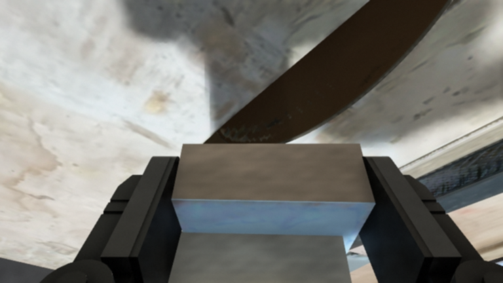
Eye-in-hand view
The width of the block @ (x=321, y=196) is 0.026 metres.
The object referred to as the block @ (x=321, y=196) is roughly 0.050 metres long.
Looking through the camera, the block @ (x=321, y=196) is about 0.081 metres away.
